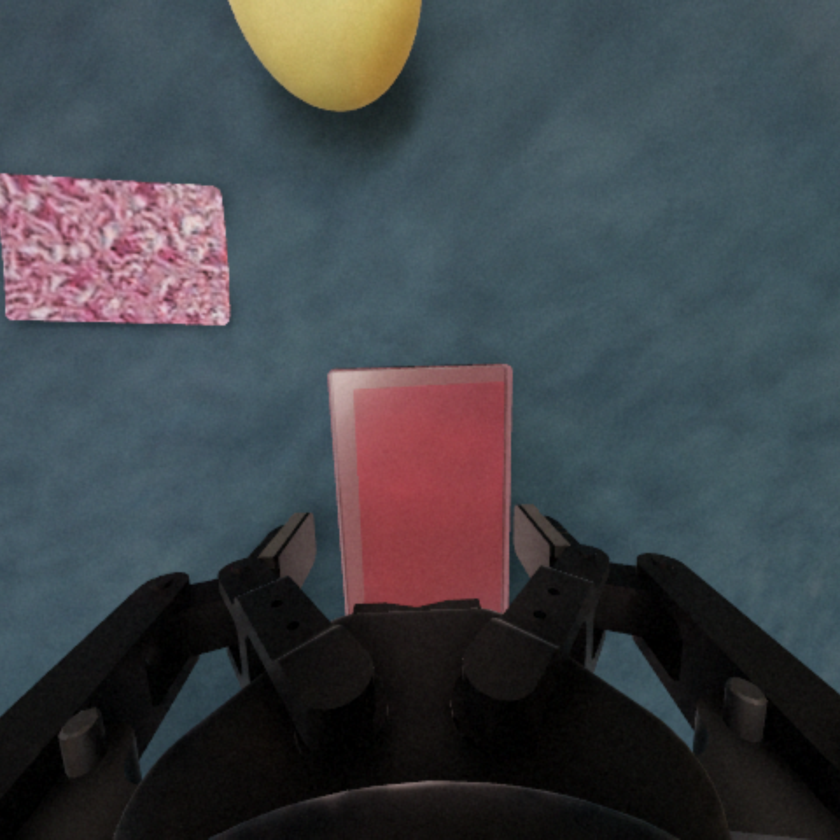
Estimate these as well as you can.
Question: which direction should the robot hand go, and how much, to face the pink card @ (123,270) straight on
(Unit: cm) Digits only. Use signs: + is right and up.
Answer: (-12.1, +10.9)

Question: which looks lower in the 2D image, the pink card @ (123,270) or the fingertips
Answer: the fingertips

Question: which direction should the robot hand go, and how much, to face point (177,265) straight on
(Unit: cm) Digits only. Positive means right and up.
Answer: (-10.0, +11.1)

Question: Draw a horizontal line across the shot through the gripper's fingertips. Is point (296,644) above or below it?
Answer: below

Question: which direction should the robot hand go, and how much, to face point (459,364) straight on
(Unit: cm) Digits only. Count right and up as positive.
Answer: (+2.2, +7.0)

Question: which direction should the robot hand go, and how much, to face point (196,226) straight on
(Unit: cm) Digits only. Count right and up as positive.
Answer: (-9.0, +12.7)

